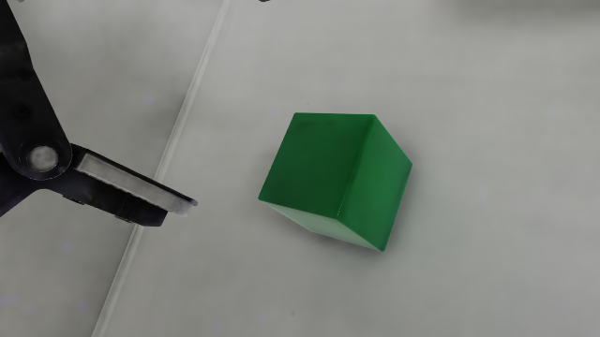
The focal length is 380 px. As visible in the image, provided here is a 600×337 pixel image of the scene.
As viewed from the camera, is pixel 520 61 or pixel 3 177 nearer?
pixel 3 177

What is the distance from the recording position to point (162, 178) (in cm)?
34.1

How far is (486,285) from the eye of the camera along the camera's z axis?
161 millimetres

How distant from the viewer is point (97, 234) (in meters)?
0.297

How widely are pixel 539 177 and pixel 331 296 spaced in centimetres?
11.2

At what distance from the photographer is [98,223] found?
0.299 m

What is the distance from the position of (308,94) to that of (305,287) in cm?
13.9

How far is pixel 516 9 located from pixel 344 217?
157 millimetres

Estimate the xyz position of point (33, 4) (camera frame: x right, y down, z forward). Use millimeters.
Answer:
(-189, -117, 273)

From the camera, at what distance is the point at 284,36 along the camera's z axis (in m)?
0.332

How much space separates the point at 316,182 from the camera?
17.1cm

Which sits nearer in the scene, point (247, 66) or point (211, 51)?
point (247, 66)

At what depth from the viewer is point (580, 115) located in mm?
170

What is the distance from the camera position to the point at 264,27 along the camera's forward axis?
358mm

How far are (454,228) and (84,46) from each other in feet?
0.970

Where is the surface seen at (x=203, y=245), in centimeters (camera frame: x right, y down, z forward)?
(-6.8, 5.5, 27.1)

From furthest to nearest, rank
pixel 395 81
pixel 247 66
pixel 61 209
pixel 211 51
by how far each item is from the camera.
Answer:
pixel 211 51 > pixel 247 66 > pixel 61 209 > pixel 395 81
